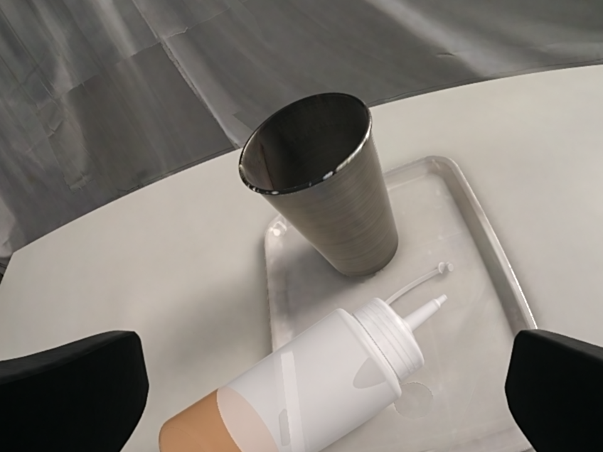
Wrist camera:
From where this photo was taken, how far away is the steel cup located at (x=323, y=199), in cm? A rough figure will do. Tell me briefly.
The steel cup located at (x=323, y=199) sits 21 centimetres from the camera.
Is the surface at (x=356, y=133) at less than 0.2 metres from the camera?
No
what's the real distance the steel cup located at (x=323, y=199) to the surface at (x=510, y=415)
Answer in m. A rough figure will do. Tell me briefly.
Straight-line distance, the steel cup located at (x=323, y=199) to the surface at (x=510, y=415): 0.18 metres.
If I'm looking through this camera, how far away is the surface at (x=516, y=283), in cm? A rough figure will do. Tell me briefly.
The distance from the camera to the surface at (x=516, y=283) is 22 centimetres.
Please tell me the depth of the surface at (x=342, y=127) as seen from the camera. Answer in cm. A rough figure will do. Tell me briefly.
From the viewpoint of this photo, the surface at (x=342, y=127) is 25 centimetres away.
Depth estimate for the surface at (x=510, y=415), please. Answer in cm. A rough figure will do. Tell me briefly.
The surface at (x=510, y=415) appears at a camera distance of 18 centimetres.
